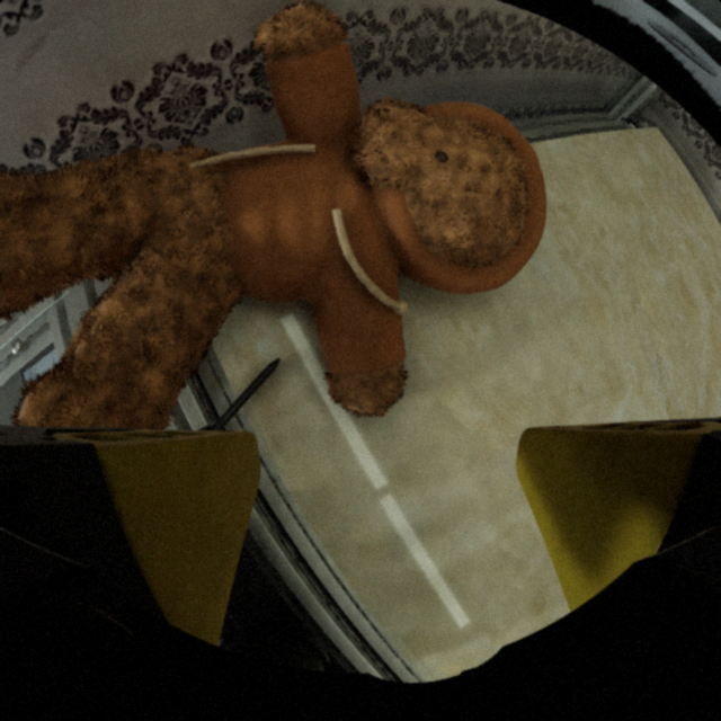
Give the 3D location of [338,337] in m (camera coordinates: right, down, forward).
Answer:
(-0.011, -0.011, 0.167)

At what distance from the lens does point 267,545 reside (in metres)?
0.184

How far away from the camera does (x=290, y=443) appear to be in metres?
0.193

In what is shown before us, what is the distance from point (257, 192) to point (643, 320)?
326 mm

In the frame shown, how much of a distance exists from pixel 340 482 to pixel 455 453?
7.2 centimetres

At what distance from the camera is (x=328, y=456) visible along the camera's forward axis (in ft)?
0.639

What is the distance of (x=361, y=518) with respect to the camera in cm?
19.1

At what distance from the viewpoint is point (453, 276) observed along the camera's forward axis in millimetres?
167

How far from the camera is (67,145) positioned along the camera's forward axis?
12.2 cm

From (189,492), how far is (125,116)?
0.210m

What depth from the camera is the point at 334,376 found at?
0.179 metres

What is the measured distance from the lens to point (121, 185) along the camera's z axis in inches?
4.48

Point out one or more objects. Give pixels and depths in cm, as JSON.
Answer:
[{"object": "brown plush toy", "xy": [251, 238], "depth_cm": 14.5}]

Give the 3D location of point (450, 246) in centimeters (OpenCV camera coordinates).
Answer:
(4.1, -5.2, 15.1)

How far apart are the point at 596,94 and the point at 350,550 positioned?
65.1cm

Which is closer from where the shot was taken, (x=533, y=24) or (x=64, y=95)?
(x=64, y=95)

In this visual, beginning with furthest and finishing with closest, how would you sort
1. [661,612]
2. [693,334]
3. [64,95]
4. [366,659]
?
[693,334], [366,659], [64,95], [661,612]

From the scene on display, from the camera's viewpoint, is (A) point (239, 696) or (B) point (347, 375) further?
(B) point (347, 375)
